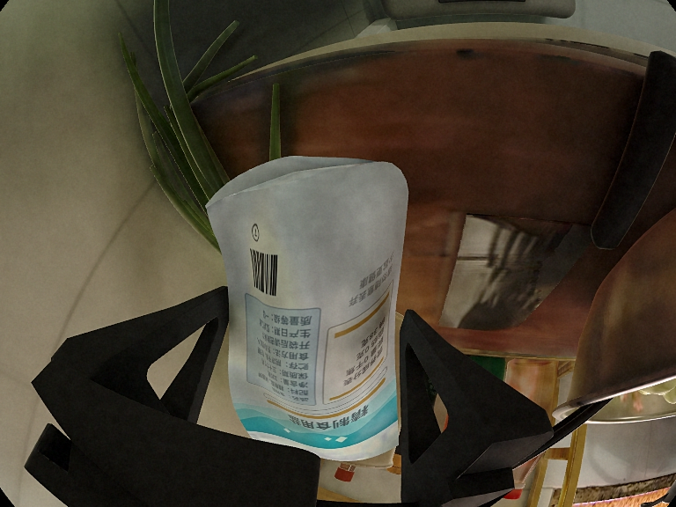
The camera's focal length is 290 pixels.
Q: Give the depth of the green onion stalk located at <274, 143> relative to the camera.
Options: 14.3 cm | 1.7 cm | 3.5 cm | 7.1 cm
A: 14.3 cm
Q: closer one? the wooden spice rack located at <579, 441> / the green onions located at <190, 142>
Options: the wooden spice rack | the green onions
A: the green onions
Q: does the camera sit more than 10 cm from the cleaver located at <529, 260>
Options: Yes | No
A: Yes
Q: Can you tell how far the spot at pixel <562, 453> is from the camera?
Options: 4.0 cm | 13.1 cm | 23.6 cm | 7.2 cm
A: 23.6 cm
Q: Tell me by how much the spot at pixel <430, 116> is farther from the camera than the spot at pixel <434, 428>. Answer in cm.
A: 2.5 cm
